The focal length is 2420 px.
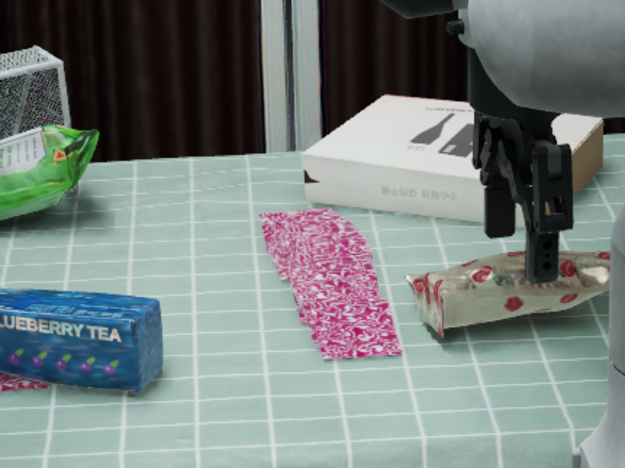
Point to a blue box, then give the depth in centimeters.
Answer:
(52, 345), 161.9 centimeters

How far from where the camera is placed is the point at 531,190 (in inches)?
65.19

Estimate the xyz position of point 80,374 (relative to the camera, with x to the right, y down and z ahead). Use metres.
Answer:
(-0.155, 0.094, 1.621)

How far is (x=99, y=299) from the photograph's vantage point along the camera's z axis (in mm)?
1638

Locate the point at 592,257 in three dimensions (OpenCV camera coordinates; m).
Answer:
(0.201, 0.017, 1.733)

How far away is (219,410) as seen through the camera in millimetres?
1588

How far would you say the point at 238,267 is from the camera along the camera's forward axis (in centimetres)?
183.6

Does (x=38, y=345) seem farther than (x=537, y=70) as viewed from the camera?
Yes

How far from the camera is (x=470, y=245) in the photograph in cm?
186.4

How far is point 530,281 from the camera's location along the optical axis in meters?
1.67

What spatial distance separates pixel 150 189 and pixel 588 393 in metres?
0.54

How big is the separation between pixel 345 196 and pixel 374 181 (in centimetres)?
3.0

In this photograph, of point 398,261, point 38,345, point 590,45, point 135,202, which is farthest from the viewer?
point 135,202

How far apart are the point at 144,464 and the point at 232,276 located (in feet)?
1.07

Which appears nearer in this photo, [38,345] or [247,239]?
[38,345]

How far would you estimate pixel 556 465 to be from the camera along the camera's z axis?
152.4cm

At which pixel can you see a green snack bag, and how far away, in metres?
(22, 168), 1.911 metres

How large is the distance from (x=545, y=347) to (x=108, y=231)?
41.4 centimetres

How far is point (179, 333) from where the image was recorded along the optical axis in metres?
1.72

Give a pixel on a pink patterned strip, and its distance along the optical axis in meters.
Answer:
(309, 255), 1.822 meters
